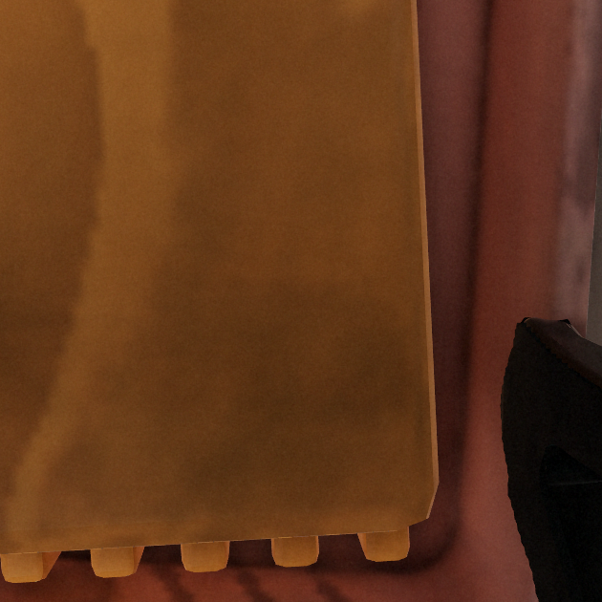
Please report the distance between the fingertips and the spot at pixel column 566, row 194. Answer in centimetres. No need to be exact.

~6cm

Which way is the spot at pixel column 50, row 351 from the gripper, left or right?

Left

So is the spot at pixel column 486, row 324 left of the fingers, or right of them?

Right

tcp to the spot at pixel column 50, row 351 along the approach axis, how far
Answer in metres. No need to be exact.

~0.01m

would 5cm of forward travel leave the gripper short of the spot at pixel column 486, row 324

No

